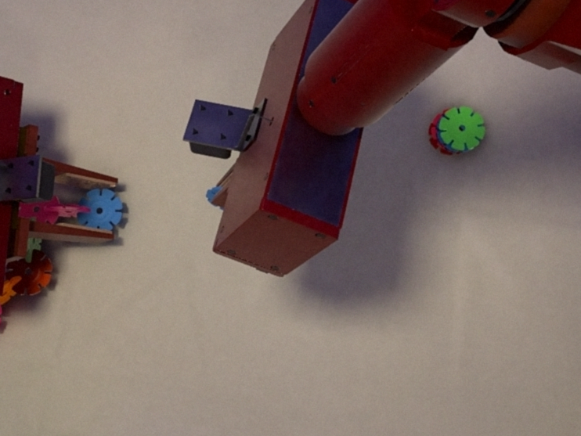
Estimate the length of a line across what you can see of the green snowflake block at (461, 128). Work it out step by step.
Actual size: about 3.2 cm
Endpoints: (459, 107), (464, 149)
Apparent size = sqrt((464 - 459)^2 + (149 - 107)^2) = 42 px
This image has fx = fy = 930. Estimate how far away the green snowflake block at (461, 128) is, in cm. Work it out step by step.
Depth = focal length * actual size / apparent size = 930 * 3.2 / 42 = 70.9 cm
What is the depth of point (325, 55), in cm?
43.2
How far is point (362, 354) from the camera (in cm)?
64.6
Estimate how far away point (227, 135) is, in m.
0.521
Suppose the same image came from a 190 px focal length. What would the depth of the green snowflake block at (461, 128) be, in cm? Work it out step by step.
Depth = focal length * actual size / apparent size = 190 * 3.2 / 42 = 14.5 cm
